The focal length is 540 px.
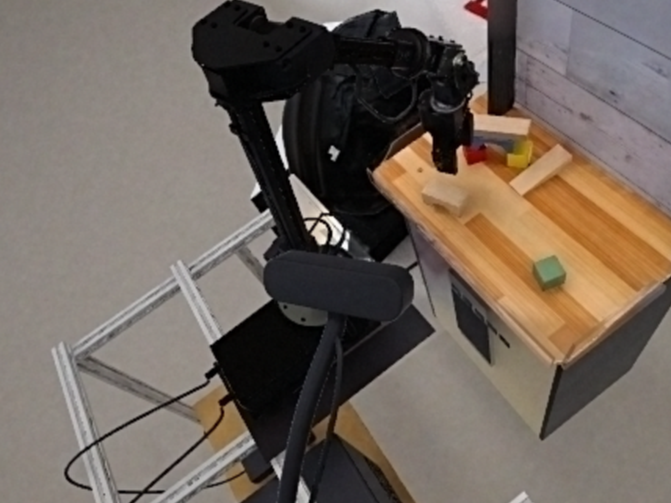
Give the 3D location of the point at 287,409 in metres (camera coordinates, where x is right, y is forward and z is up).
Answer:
(-0.057, 0.657, -0.189)

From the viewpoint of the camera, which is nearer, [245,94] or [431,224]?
[245,94]

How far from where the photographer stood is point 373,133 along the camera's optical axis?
1.006 meters

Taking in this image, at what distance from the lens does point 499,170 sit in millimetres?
793

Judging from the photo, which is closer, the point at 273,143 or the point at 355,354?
the point at 273,143

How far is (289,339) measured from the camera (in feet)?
2.054

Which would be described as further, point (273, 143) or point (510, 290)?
point (510, 290)

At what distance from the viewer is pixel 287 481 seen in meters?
0.335

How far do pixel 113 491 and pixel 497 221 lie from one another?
2.020 feet

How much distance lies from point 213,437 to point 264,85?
35.36 inches

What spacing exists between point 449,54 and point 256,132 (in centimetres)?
25.4

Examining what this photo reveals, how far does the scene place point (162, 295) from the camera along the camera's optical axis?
0.830m

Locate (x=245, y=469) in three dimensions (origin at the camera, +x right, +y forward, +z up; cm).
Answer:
(-16.7, 102.0, -40.3)

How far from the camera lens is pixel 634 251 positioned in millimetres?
683

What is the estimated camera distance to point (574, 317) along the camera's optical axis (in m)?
0.665

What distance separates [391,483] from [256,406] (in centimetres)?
46.1

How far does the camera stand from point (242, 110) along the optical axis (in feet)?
1.276
